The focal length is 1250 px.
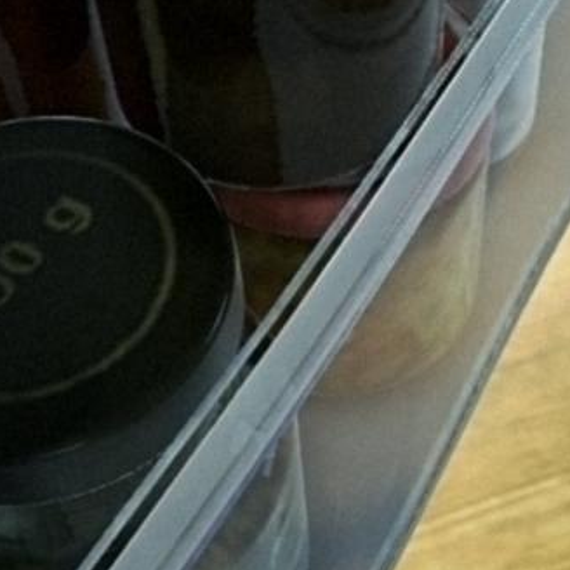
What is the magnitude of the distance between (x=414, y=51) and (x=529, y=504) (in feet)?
3.650

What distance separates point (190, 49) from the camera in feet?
0.590

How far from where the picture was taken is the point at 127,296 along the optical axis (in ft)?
0.532

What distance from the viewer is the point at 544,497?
1256 mm

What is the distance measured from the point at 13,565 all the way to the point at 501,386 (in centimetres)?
119.3

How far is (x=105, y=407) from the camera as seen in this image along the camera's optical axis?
15.2 cm

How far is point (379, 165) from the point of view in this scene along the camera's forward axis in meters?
0.179

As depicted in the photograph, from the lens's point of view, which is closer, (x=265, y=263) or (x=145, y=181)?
(x=145, y=181)

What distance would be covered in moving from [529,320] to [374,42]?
1.231 metres

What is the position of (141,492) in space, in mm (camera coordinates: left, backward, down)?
(17, -150, 25)

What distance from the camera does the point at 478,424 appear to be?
4.302 feet

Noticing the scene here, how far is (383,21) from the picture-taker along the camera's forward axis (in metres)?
0.181

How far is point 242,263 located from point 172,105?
0.043 metres

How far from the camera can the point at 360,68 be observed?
0.608ft

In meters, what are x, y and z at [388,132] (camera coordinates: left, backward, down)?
(-0.017, -0.201, -0.024)

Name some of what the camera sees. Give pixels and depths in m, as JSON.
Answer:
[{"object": "door bin", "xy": [440, 296], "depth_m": 0.203}]
